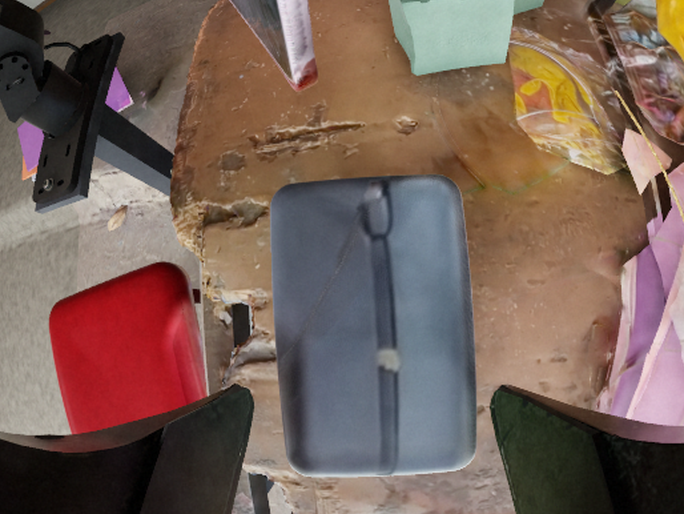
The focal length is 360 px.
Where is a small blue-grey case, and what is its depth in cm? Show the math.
Position in the image: (338, 344)
Edges: (274, 332), (473, 320)
Size in the image = √((473 - 274)² + (332 - 320)²) = 199 px
Physical size ≈ 7.2 cm
Distance = focal length · physical size / size in the image = 360 · 7.2 / 199 = 13.0 cm
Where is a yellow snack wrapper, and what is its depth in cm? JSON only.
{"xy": [554, 111], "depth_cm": 21.9}
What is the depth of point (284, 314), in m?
0.126
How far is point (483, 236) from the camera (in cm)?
22.7
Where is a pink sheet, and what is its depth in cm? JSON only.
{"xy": [627, 294], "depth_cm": 21.7}
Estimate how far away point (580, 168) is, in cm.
22.3
